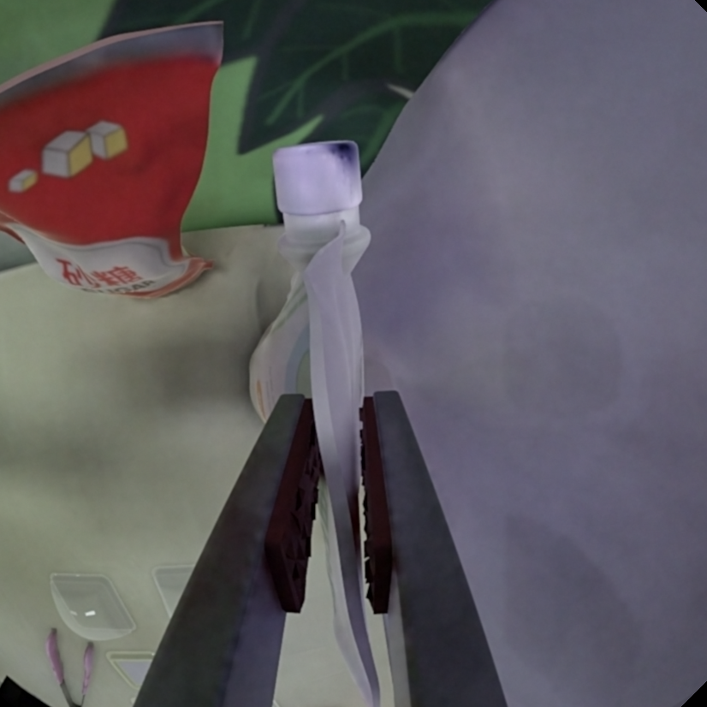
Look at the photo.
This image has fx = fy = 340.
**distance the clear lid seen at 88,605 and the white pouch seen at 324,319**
324mm.

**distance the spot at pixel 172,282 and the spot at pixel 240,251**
74mm.

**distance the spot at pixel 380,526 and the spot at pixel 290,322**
124mm.

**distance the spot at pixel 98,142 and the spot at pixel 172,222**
43mm.

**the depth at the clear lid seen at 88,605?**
161mm.

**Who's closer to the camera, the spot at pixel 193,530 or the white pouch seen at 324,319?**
The white pouch seen at 324,319.

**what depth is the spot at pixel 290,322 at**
150mm.

